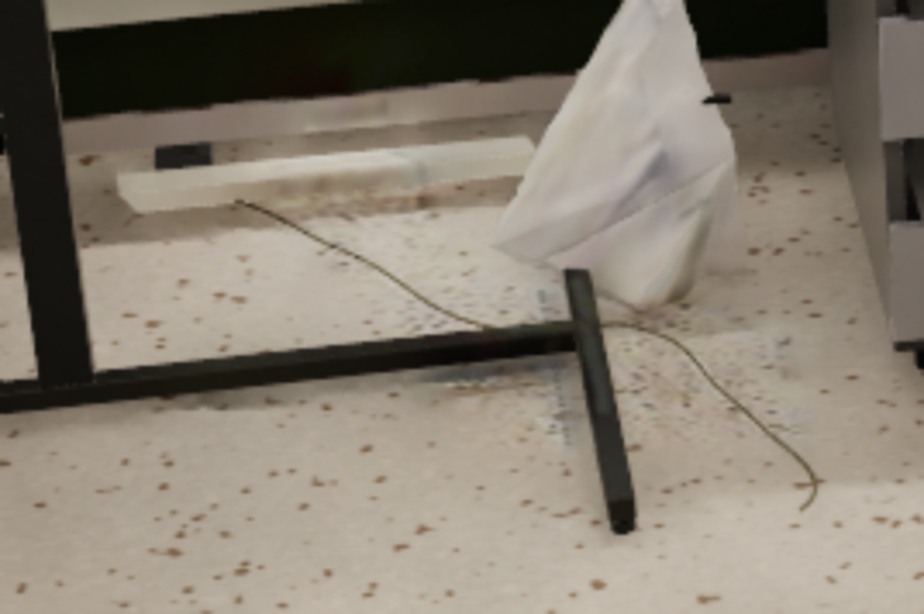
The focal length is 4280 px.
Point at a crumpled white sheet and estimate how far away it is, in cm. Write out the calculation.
Position in the image: (622, 136)
Edges: (561, 108), (741, 205)
Size in pixels = √((741 − 561)² + (205 − 108)²) = 204 px
True size ≈ 23.2 cm
Distance from the camera = focal length × true size / size in pixels = 4280 × 23.2 / 204 = 486.7 cm
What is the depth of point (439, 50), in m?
5.241
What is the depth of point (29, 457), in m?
4.677
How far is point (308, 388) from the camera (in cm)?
479.4
